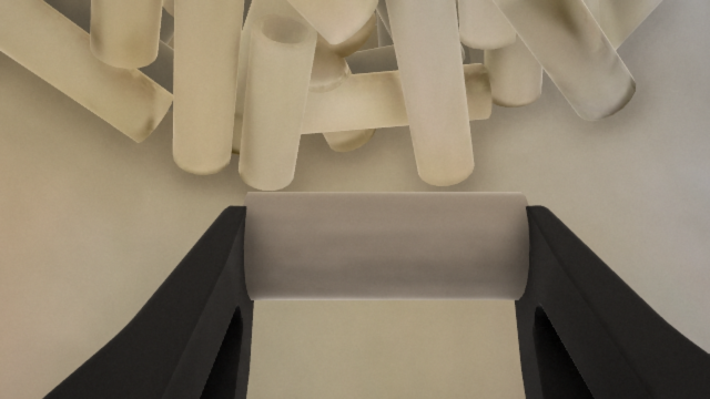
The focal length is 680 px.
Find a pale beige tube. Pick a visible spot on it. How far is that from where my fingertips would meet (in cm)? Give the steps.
Where the fingertips would meet: pixel (384, 233), depth ~ 10.7 cm
Pale beige tube: pixel (208, 111), depth ~ 18.6 cm
Ahead = object depth - fingertip depth = 18.6 - 10.7 = 7.9 cm
Right of the fingertips ~ -4.5 cm
Down from the fingertips ~ -2.9 cm
Straight-line distance = sqrt(ahead**2 + right**2 + down**2) = sqrt(7.9**2 + (-4.5)**2 + (-2.9)**2) = 9.5 cm
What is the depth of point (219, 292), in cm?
8.3
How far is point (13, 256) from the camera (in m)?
0.164
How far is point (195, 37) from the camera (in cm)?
17.0
